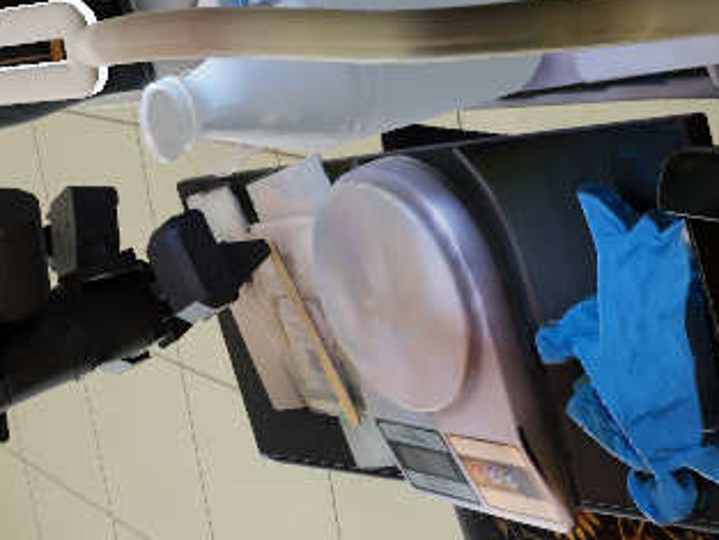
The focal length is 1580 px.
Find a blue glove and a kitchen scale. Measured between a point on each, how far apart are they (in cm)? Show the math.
Blue glove: pixel (669, 334), depth ≈ 79.1 cm
Kitchen scale: pixel (426, 311), depth ≈ 92.3 cm
Offset in the image plane ≈ 11.3 cm
Depth offset = 92.3 - 79.1 = 13.2 cm
Straight-line distance = √(offset in the image plane² + depth offset²) = √(11.3² + 13.2²) = 17.4 cm
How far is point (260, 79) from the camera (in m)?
0.772
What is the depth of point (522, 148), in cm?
86.1
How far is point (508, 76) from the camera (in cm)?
85.1
